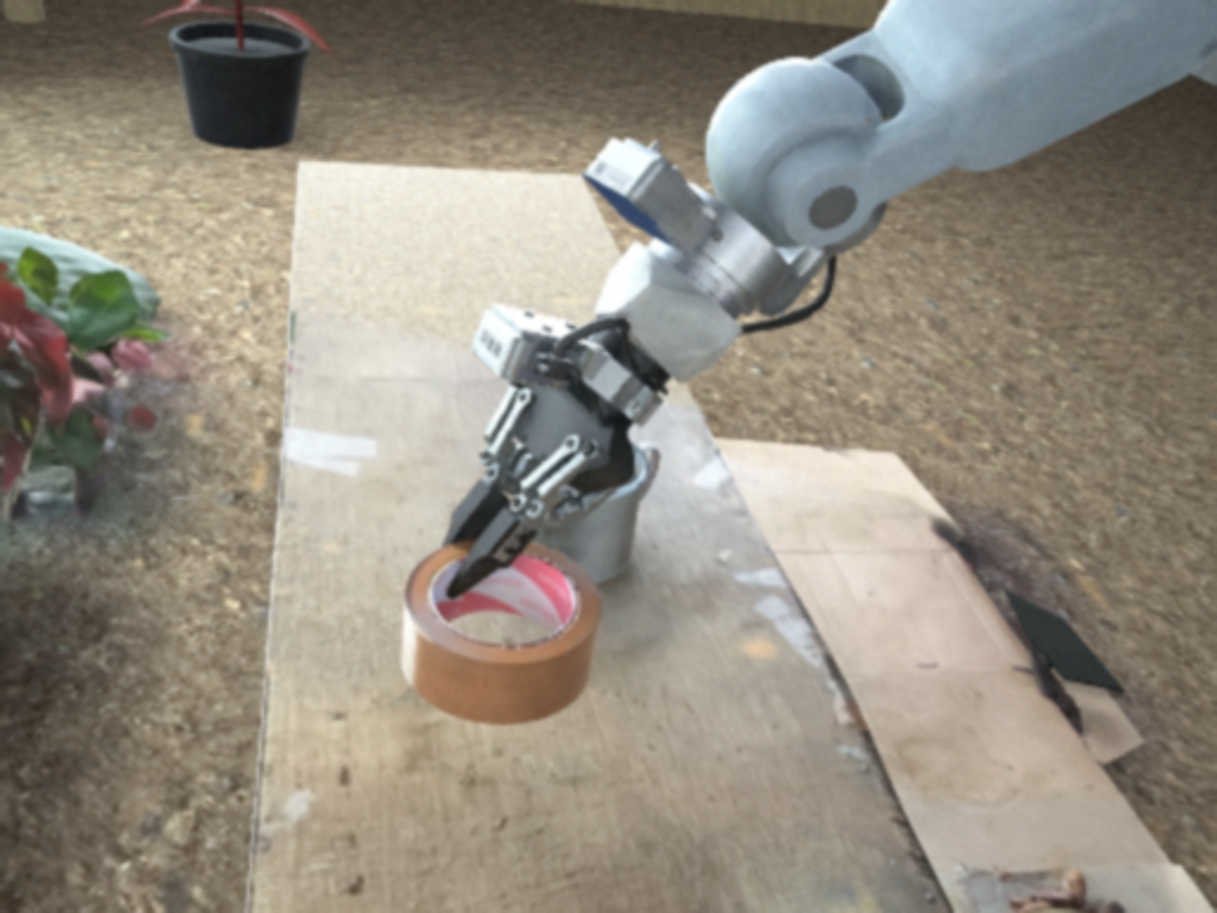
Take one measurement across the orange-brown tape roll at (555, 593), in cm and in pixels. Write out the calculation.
Physical size ≈ 10.0 cm
Edge pixels: (401, 624), (596, 640)
Apparent size = √((596 - 401)² + (640 - 624)²) = 196 px
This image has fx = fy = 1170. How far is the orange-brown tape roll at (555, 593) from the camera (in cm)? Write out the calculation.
Distance from the camera = focal length × physical size / apparent size = 1170 × 10.0 / 196 = 59.7 cm
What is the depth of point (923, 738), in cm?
111.8
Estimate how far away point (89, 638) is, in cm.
109.5
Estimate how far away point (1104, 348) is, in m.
2.034
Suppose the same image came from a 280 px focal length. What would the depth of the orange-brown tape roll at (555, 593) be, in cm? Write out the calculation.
Distance from the camera = focal length × physical size / apparent size = 280 × 10.0 / 196 = 14.3 cm
